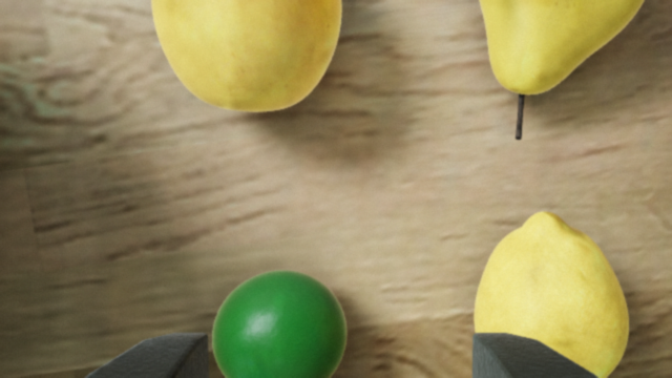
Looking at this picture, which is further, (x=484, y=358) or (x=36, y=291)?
(x=36, y=291)

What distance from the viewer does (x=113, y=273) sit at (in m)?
0.32

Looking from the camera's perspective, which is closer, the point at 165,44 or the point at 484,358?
the point at 484,358

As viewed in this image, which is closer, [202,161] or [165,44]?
[165,44]

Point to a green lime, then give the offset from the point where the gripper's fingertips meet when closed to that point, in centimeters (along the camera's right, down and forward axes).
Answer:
[261, 321], offset (-3.1, 0.6, 7.8)

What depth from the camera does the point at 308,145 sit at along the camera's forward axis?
311 millimetres

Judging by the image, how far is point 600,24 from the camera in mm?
258

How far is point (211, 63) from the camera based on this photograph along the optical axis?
0.24 metres

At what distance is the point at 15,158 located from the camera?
312 millimetres

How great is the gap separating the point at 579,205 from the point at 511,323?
8.6 cm

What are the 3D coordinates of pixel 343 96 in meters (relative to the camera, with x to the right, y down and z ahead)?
(0.004, -0.044, 0.309)

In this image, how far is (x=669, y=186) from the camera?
312 mm

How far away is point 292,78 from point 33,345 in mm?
190

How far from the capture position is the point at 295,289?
0.27 m

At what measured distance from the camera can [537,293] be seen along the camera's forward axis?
25.4cm

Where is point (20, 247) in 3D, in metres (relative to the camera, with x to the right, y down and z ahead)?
(-0.153, 0.028, 0.315)

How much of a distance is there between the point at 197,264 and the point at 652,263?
22.0cm

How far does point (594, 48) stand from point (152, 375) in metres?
0.22
